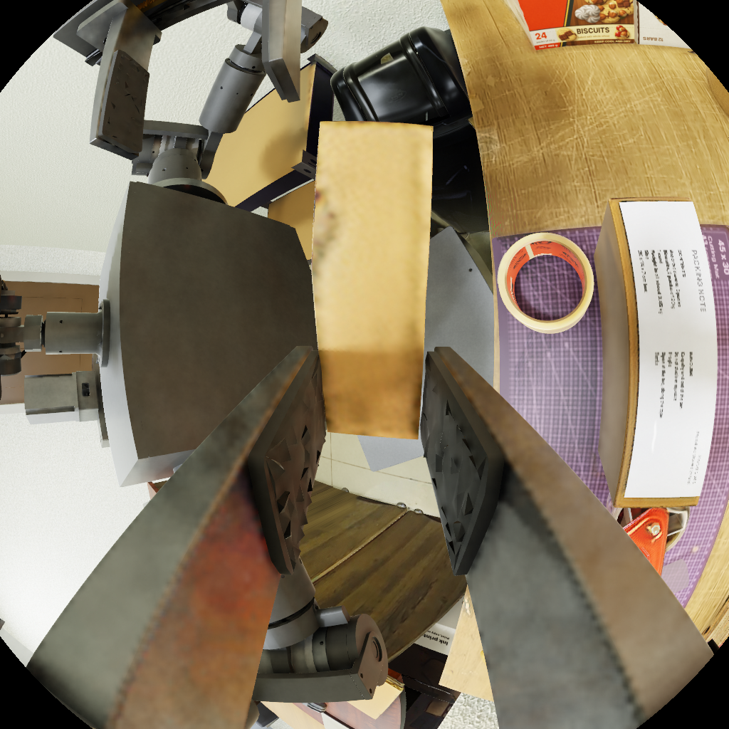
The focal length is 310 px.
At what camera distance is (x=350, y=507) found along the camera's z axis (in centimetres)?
124.8

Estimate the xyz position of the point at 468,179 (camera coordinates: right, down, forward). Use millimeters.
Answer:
(260, -463, 662)

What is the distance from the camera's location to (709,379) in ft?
0.350

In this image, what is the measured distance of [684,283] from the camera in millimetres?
115

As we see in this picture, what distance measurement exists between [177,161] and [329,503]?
1.325 meters

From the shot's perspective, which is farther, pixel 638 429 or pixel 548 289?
pixel 548 289

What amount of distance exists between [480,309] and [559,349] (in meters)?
0.497

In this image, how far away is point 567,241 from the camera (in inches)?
9.10

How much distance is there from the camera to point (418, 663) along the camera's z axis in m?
0.736

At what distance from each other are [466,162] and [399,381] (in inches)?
28.60

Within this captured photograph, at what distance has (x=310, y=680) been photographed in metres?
0.166

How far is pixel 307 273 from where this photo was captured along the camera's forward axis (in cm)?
39.5

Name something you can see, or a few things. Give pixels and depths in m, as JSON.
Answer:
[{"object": "tape roll", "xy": [525, 251], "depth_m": 0.269}, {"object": "small brown cardboard scrap", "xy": [383, 201], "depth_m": 0.059}, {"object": "small cardboard parcel", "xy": [638, 291], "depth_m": 0.136}]

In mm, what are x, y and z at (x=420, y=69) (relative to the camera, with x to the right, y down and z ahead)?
(107, -564, 403)

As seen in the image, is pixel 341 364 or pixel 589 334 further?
pixel 589 334

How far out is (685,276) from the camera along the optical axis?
0.114 m

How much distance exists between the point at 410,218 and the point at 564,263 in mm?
300

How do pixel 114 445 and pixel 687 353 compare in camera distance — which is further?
pixel 114 445
